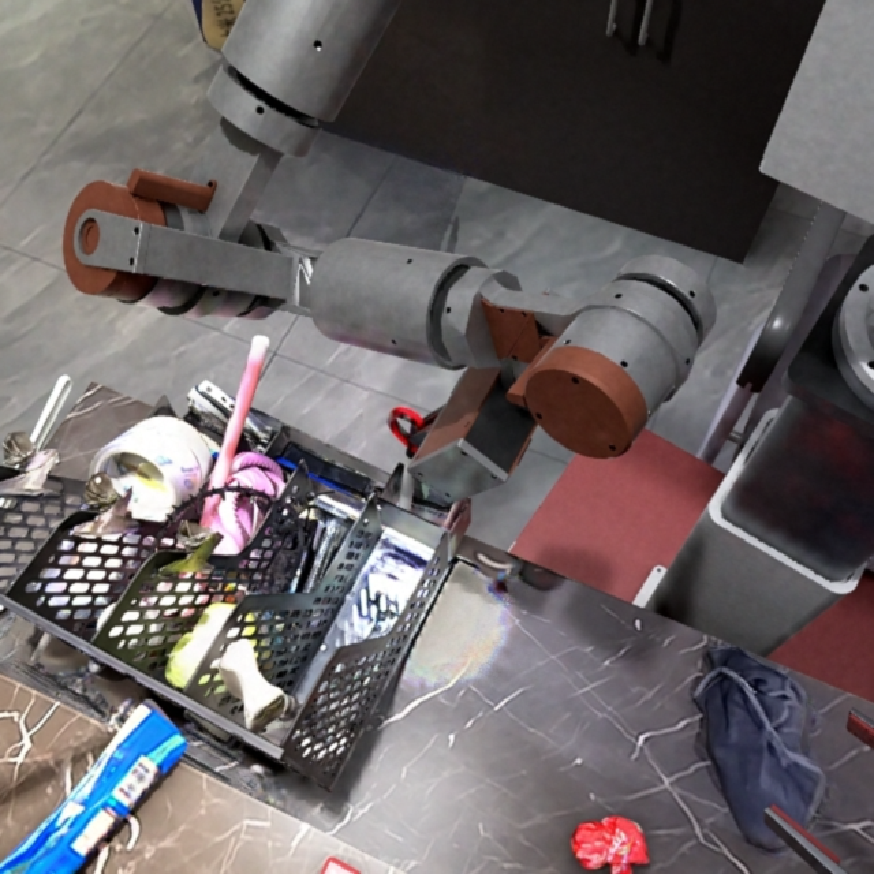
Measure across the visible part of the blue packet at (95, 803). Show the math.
Physical span ≈ 3.3 cm
Endpoints: (76, 786), (118, 823)
Span in the image = √((118 - 76)² + (823 - 786)²) = 56 px
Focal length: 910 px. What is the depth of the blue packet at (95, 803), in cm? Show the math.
Depth = focal length × physical span / span in the image = 910 × 3.3 / 56 = 53.6 cm
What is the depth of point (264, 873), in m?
0.525
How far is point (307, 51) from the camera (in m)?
0.548
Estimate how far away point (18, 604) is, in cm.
66.7
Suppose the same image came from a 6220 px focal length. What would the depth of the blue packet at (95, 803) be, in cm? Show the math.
Depth = focal length × physical span / span in the image = 6220 × 3.3 / 56 = 366.5 cm
